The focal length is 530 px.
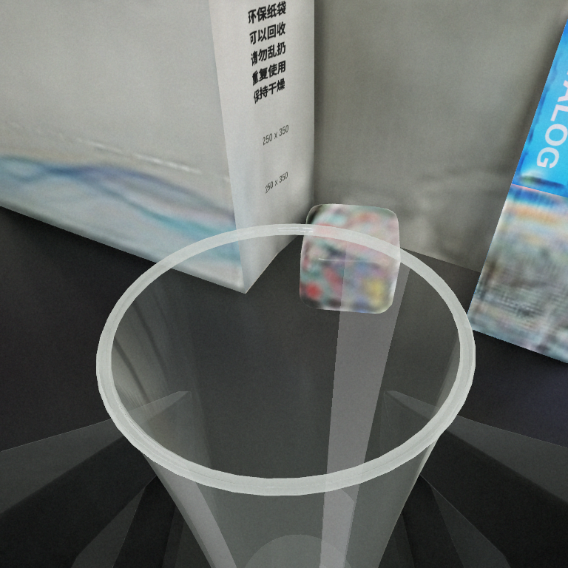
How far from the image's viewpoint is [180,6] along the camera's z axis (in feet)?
0.61

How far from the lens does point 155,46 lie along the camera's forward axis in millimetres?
200

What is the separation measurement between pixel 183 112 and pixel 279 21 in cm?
5.9

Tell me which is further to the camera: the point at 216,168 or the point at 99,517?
the point at 216,168

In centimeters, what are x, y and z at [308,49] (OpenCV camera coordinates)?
(1.1, -11.1, 25.1)

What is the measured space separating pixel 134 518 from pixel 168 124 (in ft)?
0.56

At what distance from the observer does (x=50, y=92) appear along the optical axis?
24.2 cm

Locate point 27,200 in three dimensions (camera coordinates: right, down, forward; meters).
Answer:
(-0.156, -0.051, 0.322)

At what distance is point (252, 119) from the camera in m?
0.24

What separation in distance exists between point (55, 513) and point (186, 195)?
0.21 meters

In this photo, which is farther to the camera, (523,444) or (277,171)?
(277,171)

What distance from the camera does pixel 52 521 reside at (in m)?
0.05

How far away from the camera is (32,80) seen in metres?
0.24

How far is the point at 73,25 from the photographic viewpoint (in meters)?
0.21

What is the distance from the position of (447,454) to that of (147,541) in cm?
5.3

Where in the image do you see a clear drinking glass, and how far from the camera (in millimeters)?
(245,405), 105 millimeters

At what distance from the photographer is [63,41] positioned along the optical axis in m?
0.22

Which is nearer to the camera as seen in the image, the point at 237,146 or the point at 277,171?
the point at 237,146
